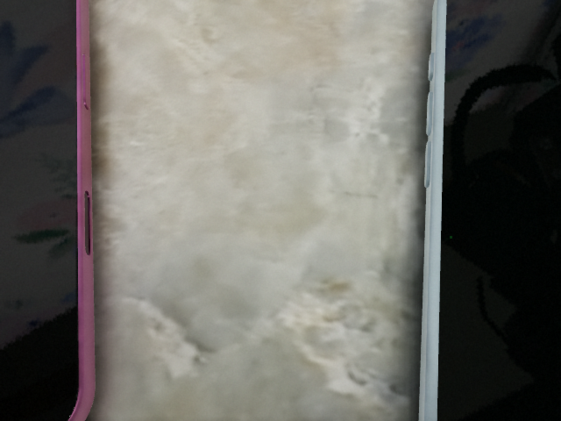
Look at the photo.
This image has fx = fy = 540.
which one closer to camera, the spot at (520,223) or the spot at (100,82)?
A: the spot at (100,82) B: the spot at (520,223)
Answer:
B
I want to know how far the spot at (87,125) is from the camera.
A: 0.145 m B: 0.238 m C: 0.088 m
Answer:
A
I'm checking: the light blue phone case seen at (436,84) further than 0.22 m from the camera?
A: No B: Yes
Answer:
A
distance from the spot at (110,31) to the spot at (520,223)?
A: 0.128 m B: 0.037 m C: 0.239 m D: 0.068 m
Answer:
A
Can you measure the spot at (162,352) to the light blue phone case seen at (436,84)?
A: 0.093 m B: 0.053 m
Answer:
A
Find the real distance, not the image one, between the spot at (550,333) and the spot at (191,144).
A: 0.053 m B: 0.182 m C: 0.338 m D: 0.098 m
Answer:
D
